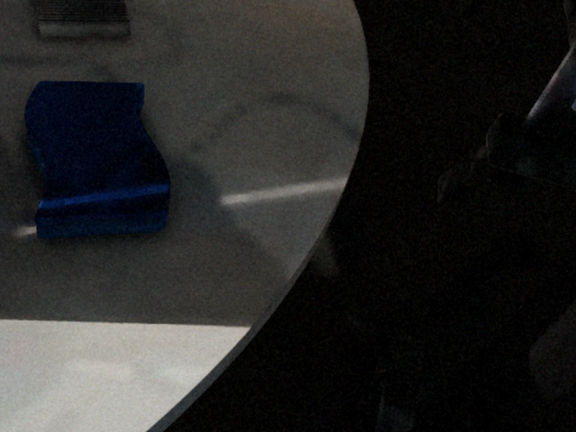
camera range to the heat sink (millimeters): 421
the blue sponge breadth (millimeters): 65
